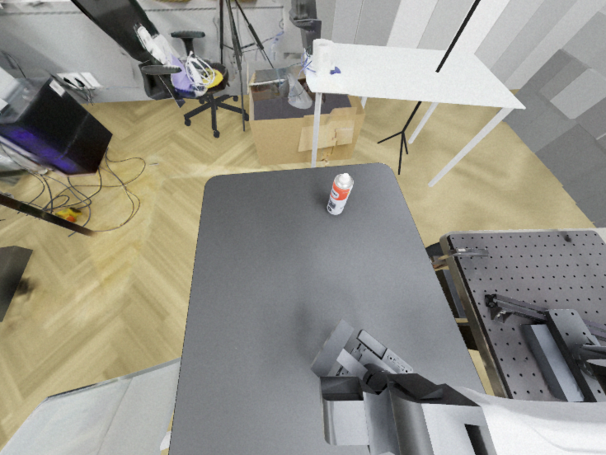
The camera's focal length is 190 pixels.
Question: Which is nearer to us in this shot, point (x=419, y=279) or point (x=221, y=404)?
a: point (x=419, y=279) b: point (x=221, y=404)
Answer: b

Question: what depth is the white can located at (x=340, y=193) at
a: 10.4 inches b: 2.8 inches c: 5.4 inches d: 19.9 inches
Answer: d

Question: Could you estimate how far point (x=216, y=415) is from the camera?
a: 15.9 inches b: 27.2 inches c: 46.5 inches
Answer: a

Question: Let me know the depth of point (x=564, y=331).
a: 11.6 inches b: 17.0 inches c: 8.0 inches d: 24.7 inches
Answer: b

Question: How far away from the viewer does point (x=246, y=438) sit?
a: 7.3 inches b: 15.4 inches c: 1.7 inches d: 3.5 inches
Answer: b

